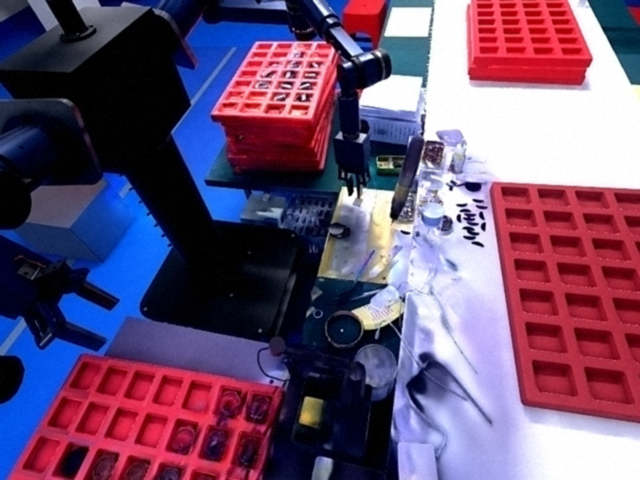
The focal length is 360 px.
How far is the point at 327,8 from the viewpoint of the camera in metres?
0.828

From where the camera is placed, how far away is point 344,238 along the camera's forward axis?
983 millimetres

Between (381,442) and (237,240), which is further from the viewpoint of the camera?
(237,240)

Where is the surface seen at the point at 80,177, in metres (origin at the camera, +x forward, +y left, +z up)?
(0.711, 0.473, 0.123)

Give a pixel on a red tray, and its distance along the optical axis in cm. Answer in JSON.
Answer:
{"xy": [99, 401], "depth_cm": 83.6}

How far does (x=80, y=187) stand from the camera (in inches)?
75.06

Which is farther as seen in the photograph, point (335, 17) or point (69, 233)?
point (69, 233)

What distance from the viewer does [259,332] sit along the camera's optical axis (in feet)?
4.042

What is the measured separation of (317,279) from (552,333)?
51.1 centimetres

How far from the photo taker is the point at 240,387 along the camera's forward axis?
82.7 cm

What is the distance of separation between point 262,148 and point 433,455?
104.2 centimetres

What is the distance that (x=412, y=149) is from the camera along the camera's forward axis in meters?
0.791

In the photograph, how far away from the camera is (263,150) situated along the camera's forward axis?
128.3 cm

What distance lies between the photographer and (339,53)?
81.9 centimetres

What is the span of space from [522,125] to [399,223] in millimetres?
505

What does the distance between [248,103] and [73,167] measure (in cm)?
68.3

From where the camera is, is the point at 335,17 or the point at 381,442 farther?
the point at 335,17

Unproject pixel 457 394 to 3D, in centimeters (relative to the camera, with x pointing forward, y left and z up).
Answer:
(64.4, -24.5, -27.6)
